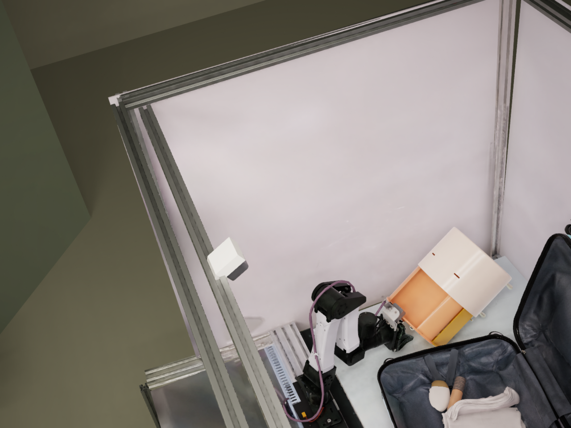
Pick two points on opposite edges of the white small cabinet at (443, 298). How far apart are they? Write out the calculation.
Real size ~ 32.2 cm
Edge pixels: (414, 329), (486, 253)
Apparent size = sqrt((486 - 414)**2 + (329 - 253)**2) = 105 px
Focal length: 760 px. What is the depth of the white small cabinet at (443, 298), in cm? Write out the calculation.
Depth = focal length * real size / apparent size = 760 * 32.2 / 105 = 233.1 cm
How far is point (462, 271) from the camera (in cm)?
224.5
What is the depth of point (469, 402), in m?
2.091
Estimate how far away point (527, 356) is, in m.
2.137
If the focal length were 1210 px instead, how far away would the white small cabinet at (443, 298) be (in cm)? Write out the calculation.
Depth = focal length * real size / apparent size = 1210 * 32.2 / 105 = 371.1 cm
